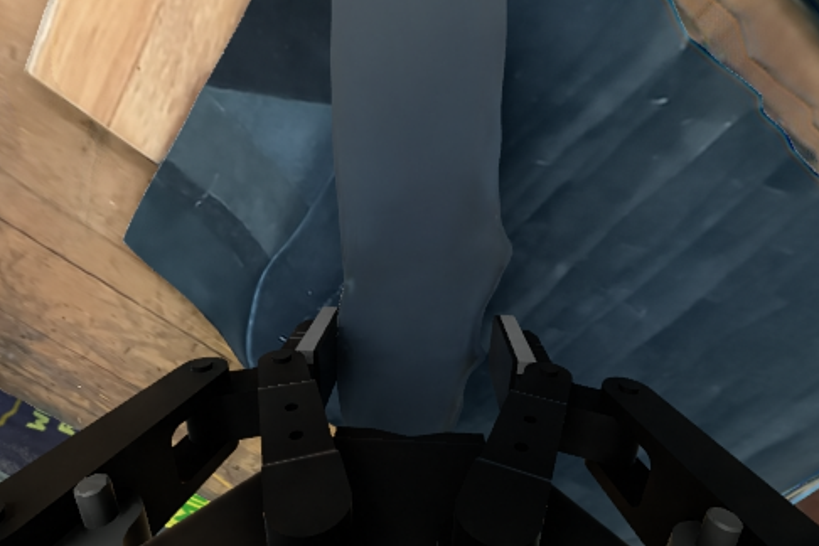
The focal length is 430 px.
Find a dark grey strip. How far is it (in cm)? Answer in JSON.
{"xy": [423, 29], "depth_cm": 11.6}
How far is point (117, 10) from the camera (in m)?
0.184
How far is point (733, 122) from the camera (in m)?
0.165
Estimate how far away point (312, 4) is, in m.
0.169
